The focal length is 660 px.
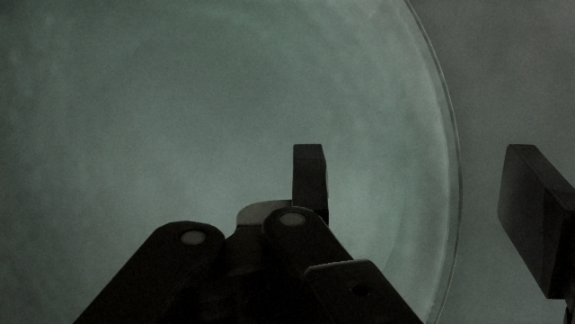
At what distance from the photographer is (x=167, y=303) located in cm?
10.2

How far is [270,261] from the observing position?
12.1 centimetres

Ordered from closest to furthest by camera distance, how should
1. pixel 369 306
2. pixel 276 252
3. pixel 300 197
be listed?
pixel 369 306 → pixel 276 252 → pixel 300 197

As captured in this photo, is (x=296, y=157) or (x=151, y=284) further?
(x=296, y=157)

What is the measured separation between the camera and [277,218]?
12.4cm

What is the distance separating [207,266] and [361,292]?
0.029m

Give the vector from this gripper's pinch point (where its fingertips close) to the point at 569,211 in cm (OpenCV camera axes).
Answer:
(2.5, 0.6, -4.0)

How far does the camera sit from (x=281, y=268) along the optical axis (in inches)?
4.47

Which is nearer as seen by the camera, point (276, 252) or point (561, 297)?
point (276, 252)

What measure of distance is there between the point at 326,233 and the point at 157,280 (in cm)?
3.1

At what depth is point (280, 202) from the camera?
0.142 metres

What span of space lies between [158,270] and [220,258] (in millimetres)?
12

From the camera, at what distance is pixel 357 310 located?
0.301 feet

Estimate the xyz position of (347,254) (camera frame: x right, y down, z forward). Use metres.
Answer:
(0.010, 0.016, 0.113)

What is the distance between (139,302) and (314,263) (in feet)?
0.095

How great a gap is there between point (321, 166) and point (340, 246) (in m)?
0.039

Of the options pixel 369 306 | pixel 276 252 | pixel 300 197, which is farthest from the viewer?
pixel 300 197

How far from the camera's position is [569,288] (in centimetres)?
13.3

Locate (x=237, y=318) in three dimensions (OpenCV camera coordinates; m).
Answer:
(-0.009, 0.029, 0.121)

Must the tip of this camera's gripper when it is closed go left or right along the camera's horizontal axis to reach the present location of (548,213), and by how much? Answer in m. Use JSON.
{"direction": "right", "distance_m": 0.024}

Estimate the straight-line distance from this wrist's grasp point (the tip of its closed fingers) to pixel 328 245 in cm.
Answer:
6.3

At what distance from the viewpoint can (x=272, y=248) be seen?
0.385 feet

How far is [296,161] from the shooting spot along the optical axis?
0.508ft

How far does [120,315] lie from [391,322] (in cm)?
4.0

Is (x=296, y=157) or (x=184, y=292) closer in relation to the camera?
(x=184, y=292)

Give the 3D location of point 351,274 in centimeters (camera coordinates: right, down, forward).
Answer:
(1.0, 1.7, 10.0)
